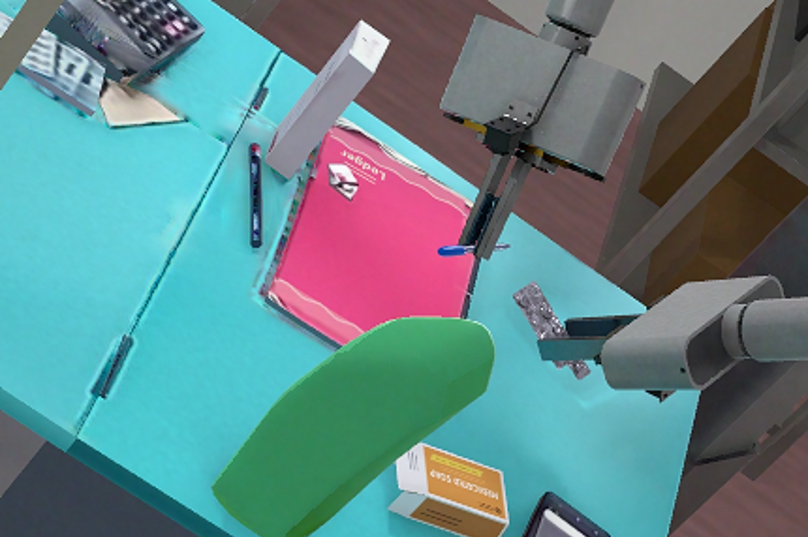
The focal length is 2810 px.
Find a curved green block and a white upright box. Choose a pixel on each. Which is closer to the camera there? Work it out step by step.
Curved green block: pixel (423, 376), depth ≈ 218.4 cm
White upright box: pixel (303, 117), depth ≈ 252.4 cm
Depths: 218.4 < 252.4
Closer to the camera: curved green block
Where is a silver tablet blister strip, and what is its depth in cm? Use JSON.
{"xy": [534, 303], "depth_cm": 248.4}
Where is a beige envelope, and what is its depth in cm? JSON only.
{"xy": [115, 104], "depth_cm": 248.4}
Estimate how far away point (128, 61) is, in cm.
251.3
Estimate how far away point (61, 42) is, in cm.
248.4
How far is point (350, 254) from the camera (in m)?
2.538
